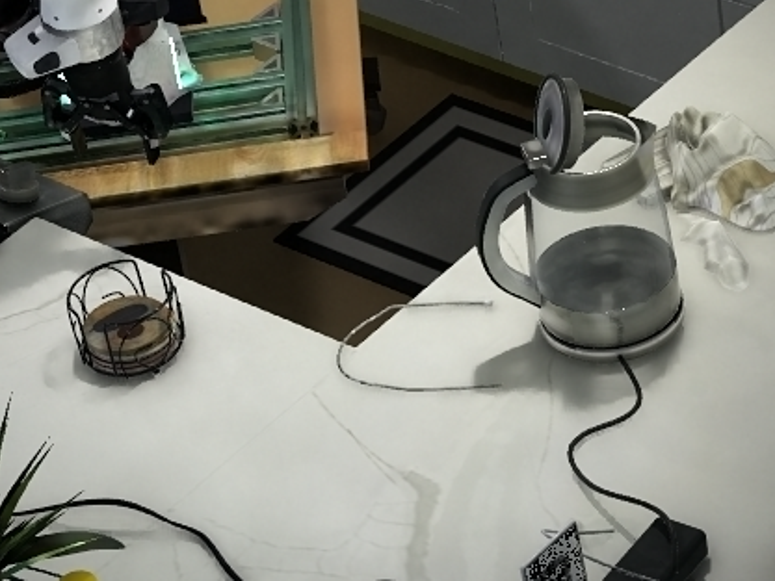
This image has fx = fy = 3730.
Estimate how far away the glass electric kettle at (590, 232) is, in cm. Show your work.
Actual span: about 25.2 cm
Edges: (544, 324), (647, 120)
Span in the image = sqrt((647 - 544)^2 + (324 - 120)^2) = 229 px
Distance = focal length * actual span / span in the image = 3730 * 25.2 / 229 = 410.5 cm
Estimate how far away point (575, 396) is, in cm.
398.5
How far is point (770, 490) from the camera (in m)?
3.809
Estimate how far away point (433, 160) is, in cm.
595.5
